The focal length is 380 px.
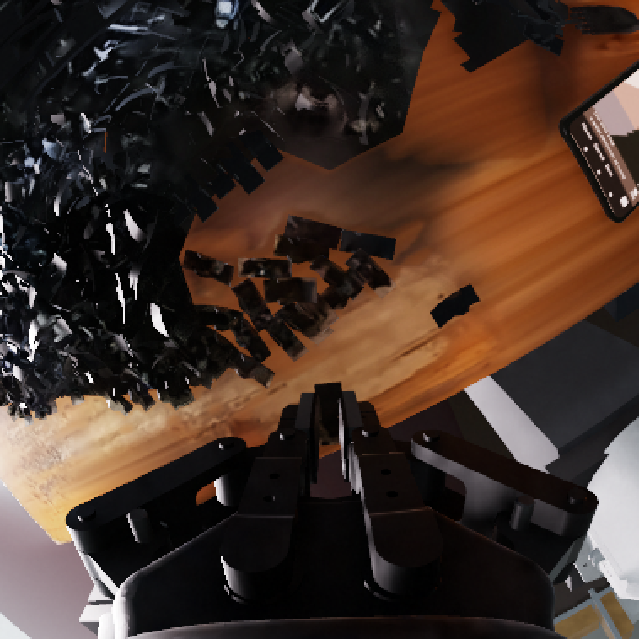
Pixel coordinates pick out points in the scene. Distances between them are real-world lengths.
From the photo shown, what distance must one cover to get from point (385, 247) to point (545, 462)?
266 millimetres

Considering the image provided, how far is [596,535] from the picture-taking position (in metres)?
0.21

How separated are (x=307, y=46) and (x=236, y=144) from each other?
68 mm

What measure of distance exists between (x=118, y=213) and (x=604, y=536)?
395 millimetres

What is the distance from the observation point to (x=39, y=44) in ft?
0.42

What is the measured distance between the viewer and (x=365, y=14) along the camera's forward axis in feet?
0.54

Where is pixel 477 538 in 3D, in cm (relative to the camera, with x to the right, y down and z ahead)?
(3.2, 4.4, 6.4)

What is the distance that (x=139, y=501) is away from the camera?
7.8 cm

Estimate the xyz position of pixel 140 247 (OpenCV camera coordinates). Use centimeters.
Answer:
(-9.9, -4.0, 19.3)

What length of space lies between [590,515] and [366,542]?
52 millimetres

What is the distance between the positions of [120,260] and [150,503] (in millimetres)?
156

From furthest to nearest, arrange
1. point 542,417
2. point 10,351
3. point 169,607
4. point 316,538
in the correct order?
point 542,417
point 10,351
point 316,538
point 169,607

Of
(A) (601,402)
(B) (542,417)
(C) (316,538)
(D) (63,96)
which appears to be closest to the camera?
(C) (316,538)

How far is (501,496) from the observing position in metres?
0.08

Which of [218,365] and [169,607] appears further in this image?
[218,365]

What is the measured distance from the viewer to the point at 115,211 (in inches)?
7.25

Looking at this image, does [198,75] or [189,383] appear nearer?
[198,75]

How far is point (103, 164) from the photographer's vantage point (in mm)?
177

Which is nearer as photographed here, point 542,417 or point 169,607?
point 169,607

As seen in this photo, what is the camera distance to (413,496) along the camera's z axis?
0.238 feet

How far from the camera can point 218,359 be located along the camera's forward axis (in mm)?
224

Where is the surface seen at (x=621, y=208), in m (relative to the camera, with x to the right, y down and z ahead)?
(0.200, -0.075, 0.190)

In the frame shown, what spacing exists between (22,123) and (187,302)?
157 mm
